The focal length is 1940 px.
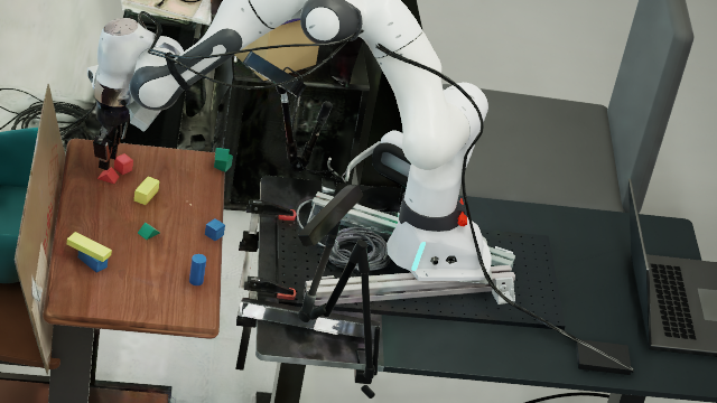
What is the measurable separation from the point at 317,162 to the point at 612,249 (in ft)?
3.976

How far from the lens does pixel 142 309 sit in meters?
3.874

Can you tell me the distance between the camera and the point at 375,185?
5537 millimetres

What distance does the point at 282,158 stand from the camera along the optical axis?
5.302 m

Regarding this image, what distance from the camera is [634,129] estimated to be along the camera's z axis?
482.7 centimetres

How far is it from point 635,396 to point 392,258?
0.684m

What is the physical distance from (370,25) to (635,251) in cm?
80.9

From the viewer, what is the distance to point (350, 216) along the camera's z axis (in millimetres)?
4220

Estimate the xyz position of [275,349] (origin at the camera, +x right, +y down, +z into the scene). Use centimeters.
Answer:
(-16.8, 30.0, 390.7)

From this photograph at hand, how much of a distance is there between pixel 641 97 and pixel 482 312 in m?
0.978

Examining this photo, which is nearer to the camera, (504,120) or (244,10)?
(244,10)

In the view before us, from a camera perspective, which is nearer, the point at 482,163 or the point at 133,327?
the point at 133,327

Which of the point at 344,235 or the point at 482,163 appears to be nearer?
the point at 344,235

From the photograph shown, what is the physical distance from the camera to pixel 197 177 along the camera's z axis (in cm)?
424.4

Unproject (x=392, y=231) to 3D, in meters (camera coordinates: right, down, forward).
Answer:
(0.074, 0.064, 4.204)

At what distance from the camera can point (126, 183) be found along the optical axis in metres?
4.189

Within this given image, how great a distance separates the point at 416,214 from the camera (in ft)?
13.147
